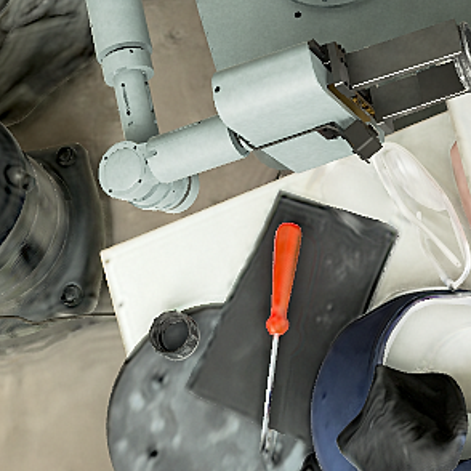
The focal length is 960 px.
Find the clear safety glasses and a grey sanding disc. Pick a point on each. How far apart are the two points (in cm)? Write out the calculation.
Clear safety glasses: at (404, 170), depth ~ 98.2 cm
Grey sanding disc: at (188, 454), depth ~ 91.5 cm
Gap in the image plane ~ 33.9 cm
Depth gap = 98.2 - 91.5 = 6.7 cm
Total distance = sqrt(gap in the image plane**2 + depth gap**2) = sqrt(33.9**2 + 6.7**2) = 34.6 cm
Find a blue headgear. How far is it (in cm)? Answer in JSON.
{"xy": [334, 406], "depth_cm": 89.3}
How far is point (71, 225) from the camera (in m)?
1.782
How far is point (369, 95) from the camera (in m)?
0.815
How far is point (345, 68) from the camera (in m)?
0.742
